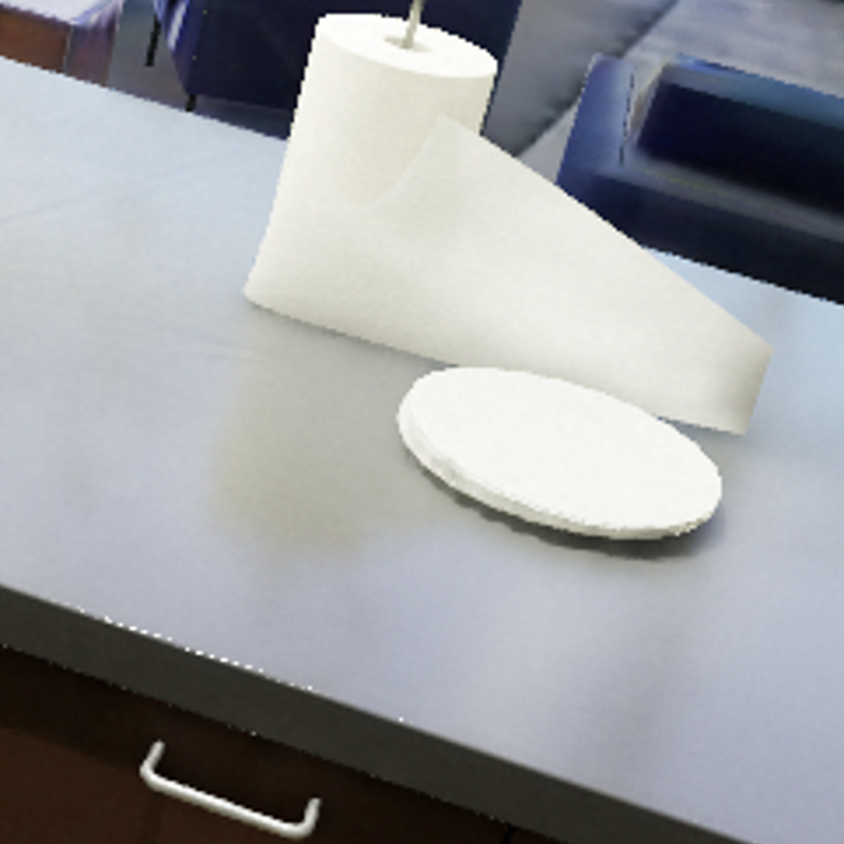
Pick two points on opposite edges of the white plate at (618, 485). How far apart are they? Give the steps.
True size ≈ 22.5 cm
Opposite edges: (409, 402), (720, 495)
Size in pixels = √((720 − 409)² + (495 − 402)²) = 325 px
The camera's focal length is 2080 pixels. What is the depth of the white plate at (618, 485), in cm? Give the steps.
Depth = focal length × true size ÷ size in pixels = 2080 × 22.5 ÷ 325 = 144.0 cm
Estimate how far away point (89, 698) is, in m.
1.217
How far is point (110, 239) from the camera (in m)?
1.721
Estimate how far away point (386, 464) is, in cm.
144.1
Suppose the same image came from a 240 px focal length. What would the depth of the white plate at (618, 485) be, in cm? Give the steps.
Depth = focal length × true size ÷ size in pixels = 240 × 22.5 ÷ 325 = 16.6 cm
